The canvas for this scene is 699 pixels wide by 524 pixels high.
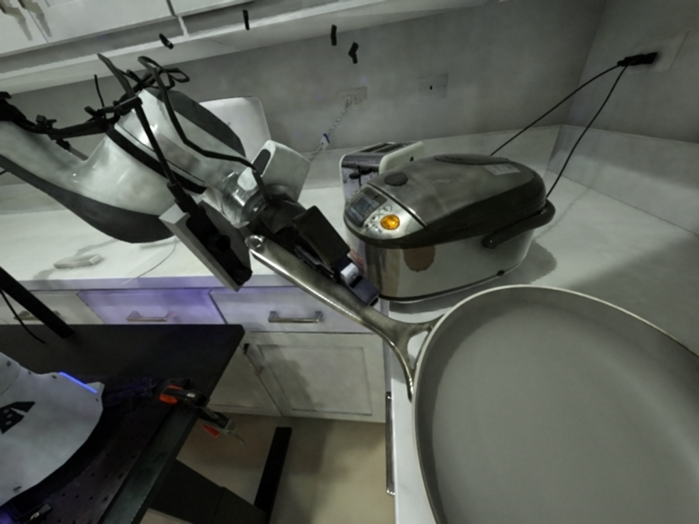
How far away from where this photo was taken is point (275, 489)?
0.882 m

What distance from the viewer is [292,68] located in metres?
0.867

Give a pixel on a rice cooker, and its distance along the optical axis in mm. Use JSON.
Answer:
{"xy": [407, 215], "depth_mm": 316}

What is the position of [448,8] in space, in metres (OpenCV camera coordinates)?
(0.300, -0.767, 0.713)

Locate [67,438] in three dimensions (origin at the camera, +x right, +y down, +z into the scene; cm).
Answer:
(-44.3, 27.7, 37.0)

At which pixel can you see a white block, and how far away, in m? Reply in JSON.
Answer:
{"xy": [71, 264], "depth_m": 0.692}

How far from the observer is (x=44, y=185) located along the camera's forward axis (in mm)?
222

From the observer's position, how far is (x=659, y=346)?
21.2cm

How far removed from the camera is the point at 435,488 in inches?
7.24

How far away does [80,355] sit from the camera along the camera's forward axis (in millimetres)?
606

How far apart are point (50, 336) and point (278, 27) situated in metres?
1.102

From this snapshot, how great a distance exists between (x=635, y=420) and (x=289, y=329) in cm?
65.6

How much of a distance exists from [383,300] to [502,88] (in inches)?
34.25

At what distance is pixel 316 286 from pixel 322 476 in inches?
44.39

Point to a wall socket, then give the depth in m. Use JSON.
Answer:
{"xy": [661, 64], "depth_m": 0.559}

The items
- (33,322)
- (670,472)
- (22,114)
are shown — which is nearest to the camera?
(670,472)

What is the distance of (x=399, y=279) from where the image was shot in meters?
0.354

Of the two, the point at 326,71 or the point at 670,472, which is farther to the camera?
the point at 326,71

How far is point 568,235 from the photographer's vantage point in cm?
54.2

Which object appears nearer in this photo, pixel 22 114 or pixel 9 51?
pixel 22 114
